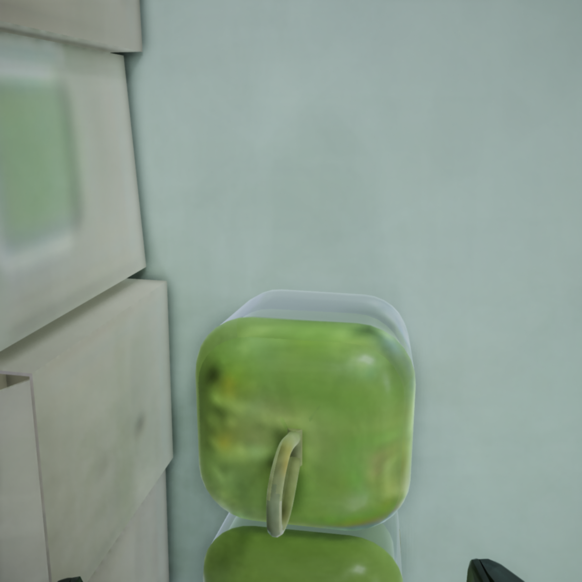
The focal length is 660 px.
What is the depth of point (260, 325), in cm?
13.3
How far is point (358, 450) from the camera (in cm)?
12.8
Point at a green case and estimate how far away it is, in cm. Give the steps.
Location: (306, 437)
Edges: (197, 423), (412, 435)
Apparent size = sqrt((412 - 197)^2 + (435 - 423)^2) = 215 px
True size ≈ 4.4 cm
Distance from the camera = focal length * true size / apparent size = 660 * 4.4 / 215 = 13.5 cm
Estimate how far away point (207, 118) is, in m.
0.161
